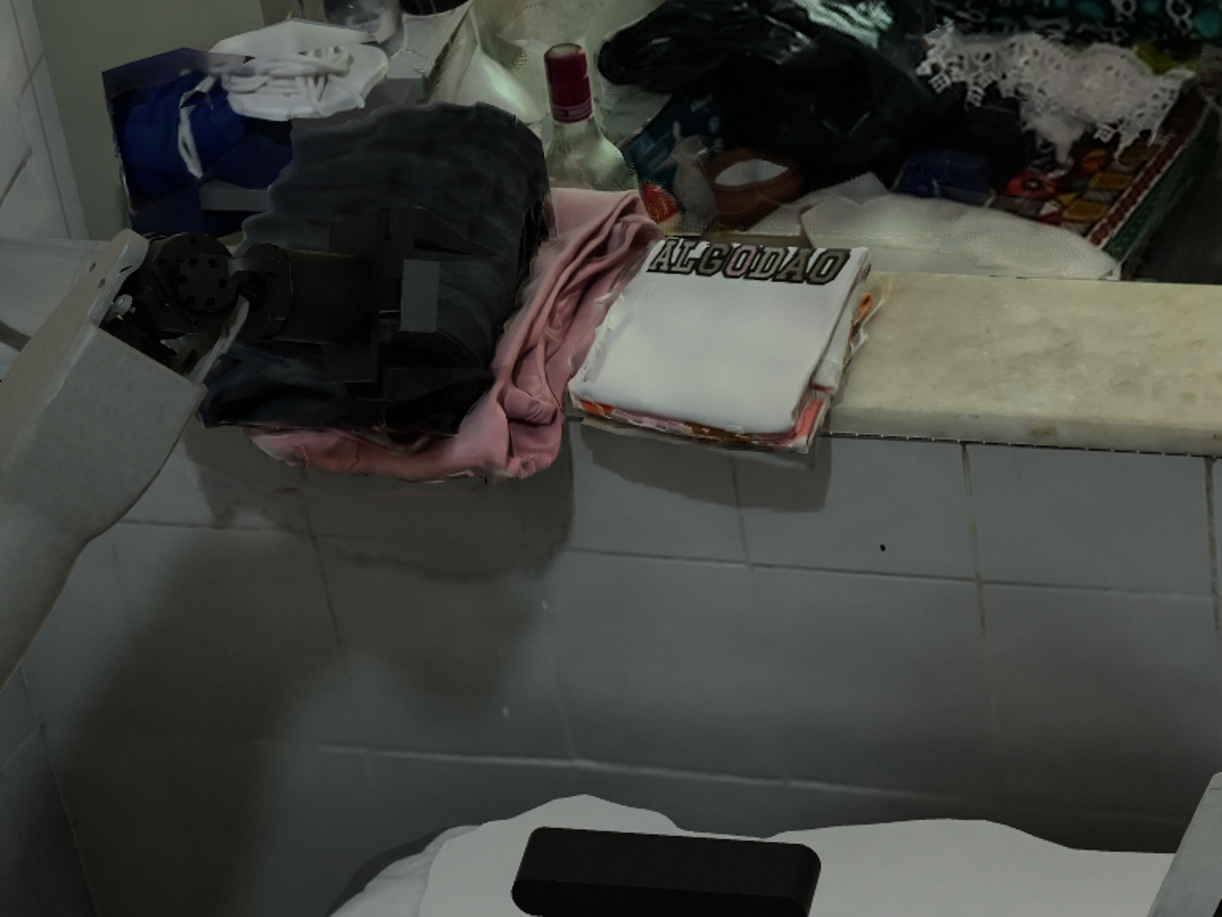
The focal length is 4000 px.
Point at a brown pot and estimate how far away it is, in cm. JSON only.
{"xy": [772, 175], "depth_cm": 370.2}
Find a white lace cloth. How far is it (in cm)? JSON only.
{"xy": [1138, 89], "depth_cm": 365.7}
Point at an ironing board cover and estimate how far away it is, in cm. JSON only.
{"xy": [411, 863], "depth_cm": 292.9}
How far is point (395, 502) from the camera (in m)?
2.930
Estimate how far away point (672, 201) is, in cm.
360.2
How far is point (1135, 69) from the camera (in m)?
3.662
